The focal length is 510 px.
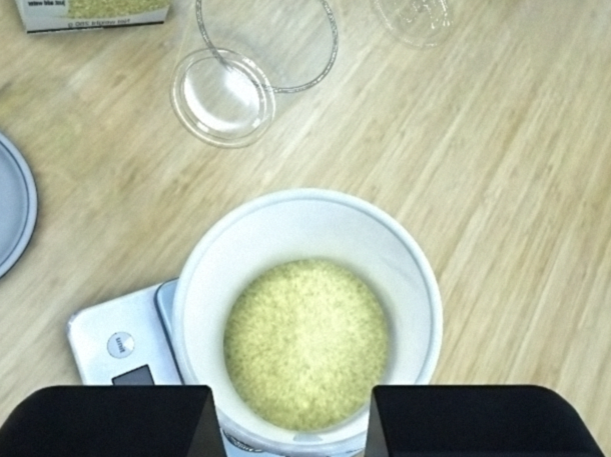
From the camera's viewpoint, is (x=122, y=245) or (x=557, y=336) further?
(x=557, y=336)

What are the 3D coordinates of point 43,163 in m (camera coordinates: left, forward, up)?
(0.164, 0.322, 0.041)

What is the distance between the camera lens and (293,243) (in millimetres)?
184

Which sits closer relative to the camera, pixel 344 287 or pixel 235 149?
pixel 344 287

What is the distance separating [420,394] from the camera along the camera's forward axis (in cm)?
5.2

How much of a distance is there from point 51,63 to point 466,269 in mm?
355

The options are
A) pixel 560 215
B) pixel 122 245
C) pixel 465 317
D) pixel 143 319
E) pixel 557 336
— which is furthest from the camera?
pixel 560 215

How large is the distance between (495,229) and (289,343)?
336mm

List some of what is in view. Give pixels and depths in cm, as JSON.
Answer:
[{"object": "yellow grains", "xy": [308, 339], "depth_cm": 18.8}, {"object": "clear drinking glass", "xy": [248, 64], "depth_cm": 38.8}]

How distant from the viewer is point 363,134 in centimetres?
43.0

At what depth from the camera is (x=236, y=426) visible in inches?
5.07

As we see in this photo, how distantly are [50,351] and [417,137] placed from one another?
0.33m

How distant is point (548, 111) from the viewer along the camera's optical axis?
0.53 m

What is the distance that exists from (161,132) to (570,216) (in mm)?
400

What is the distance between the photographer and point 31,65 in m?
0.33

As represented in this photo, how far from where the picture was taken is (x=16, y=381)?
0.29m

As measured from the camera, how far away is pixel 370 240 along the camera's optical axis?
16.5cm

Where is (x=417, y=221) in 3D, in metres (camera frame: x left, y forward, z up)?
(-0.094, 0.434, 0.006)
